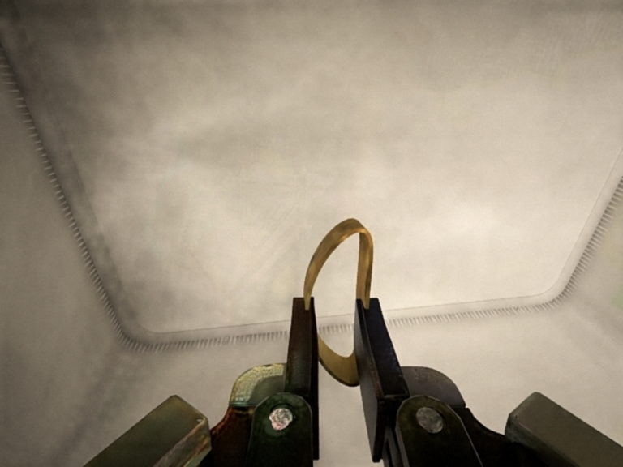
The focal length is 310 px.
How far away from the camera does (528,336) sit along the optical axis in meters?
0.236

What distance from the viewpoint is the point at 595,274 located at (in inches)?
9.13

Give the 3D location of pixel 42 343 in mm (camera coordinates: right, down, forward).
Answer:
(-136, 55, 155)

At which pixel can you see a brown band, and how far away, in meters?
(345, 230), 0.088 meters

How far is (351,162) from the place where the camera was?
0.181 m

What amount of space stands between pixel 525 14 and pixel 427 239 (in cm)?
13.1

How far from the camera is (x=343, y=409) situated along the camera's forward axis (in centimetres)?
19.2

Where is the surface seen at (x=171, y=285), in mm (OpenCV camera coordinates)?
(-95, 35, 208)

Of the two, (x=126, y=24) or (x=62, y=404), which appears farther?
(x=62, y=404)

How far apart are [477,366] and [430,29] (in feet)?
0.695

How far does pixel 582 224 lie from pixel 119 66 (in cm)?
30.6

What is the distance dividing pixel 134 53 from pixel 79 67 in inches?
1.03

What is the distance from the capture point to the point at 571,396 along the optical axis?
0.646 ft

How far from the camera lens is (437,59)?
0.522 ft

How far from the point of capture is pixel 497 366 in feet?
0.704

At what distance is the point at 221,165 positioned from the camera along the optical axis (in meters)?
0.173

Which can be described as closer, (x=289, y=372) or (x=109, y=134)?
(x=289, y=372)

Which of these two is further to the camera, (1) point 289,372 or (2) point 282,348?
(2) point 282,348
